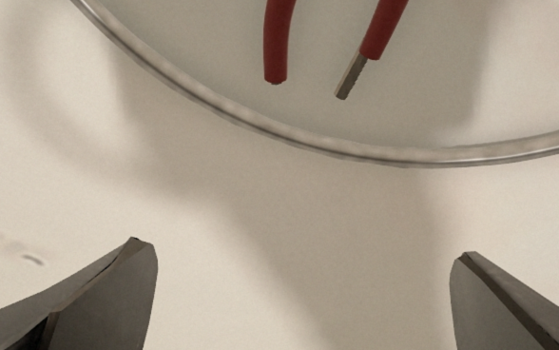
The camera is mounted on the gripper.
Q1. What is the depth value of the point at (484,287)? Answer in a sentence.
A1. Seen from the camera, the point at (484,287) lies at a depth of 119 millimeters.

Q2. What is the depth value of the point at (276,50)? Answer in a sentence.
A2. Seen from the camera, the point at (276,50) lies at a depth of 238 millimeters.

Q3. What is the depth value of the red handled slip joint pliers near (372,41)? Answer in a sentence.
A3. Seen from the camera, the red handled slip joint pliers near (372,41) lies at a depth of 234 millimeters.

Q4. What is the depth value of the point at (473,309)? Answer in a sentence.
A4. Seen from the camera, the point at (473,309) lies at a depth of 128 millimeters.

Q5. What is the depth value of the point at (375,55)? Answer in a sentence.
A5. Seen from the camera, the point at (375,55) lies at a depth of 238 millimeters.

